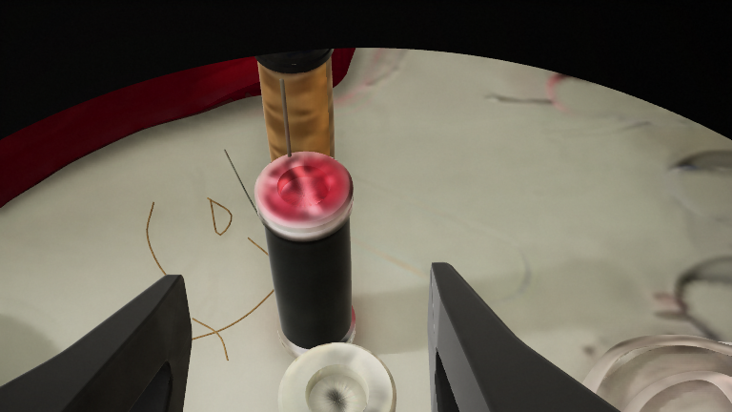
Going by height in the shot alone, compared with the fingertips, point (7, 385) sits lower.
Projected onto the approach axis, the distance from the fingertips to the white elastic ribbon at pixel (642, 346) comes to 39 mm.
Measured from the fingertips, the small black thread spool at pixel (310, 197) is 30 mm away.
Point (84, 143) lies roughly 127 mm from the fingertips.
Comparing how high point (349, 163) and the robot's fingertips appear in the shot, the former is higher.
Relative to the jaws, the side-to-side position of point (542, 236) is 58 mm right.
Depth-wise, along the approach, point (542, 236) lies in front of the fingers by 76 mm.
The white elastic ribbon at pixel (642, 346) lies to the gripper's right.
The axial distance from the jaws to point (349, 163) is 100 mm.
